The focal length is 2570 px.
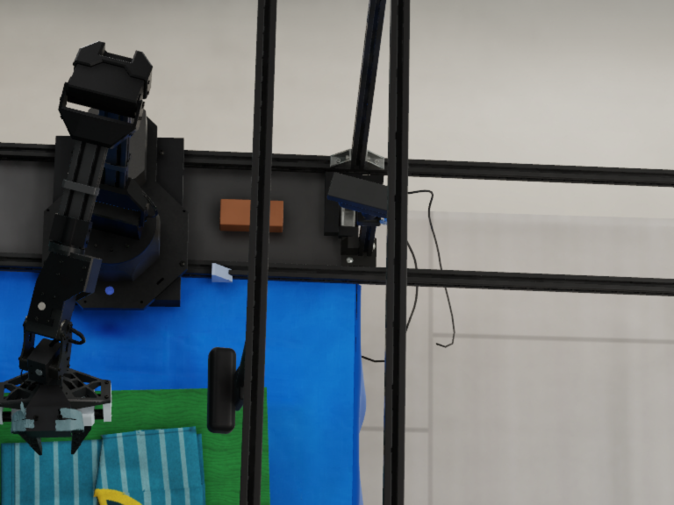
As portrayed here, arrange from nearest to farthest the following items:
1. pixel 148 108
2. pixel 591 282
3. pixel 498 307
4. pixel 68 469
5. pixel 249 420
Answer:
pixel 249 420
pixel 68 469
pixel 591 282
pixel 148 108
pixel 498 307

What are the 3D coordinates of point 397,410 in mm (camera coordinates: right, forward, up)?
(60, 2520, -155)

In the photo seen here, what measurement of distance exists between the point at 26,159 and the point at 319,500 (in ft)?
2.15

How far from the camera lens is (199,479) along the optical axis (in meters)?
3.43

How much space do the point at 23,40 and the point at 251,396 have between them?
148.2 centimetres

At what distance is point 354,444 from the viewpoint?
3.57m

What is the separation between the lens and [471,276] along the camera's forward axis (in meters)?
3.65

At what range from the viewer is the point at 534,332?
4.43 meters

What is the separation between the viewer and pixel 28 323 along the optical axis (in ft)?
10.63

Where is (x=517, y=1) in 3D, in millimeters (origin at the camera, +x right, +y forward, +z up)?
(262, 3731, 365)

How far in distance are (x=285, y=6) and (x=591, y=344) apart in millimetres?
987

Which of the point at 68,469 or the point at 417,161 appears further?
the point at 417,161

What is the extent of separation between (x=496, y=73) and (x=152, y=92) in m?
0.54

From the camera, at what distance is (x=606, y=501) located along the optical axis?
4.32m

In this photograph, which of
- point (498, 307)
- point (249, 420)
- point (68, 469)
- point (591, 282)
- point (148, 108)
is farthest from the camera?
point (498, 307)

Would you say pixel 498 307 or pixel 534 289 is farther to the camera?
pixel 498 307

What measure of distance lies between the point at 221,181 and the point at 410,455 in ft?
2.70

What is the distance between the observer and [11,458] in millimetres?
3438

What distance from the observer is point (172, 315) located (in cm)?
362.9

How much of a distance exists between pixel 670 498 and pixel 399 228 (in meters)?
1.85

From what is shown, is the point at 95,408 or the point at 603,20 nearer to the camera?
the point at 95,408

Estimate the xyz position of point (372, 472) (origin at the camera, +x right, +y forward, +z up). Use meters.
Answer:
(0.060, 4.322, -0.370)

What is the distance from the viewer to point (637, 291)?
143.93 inches
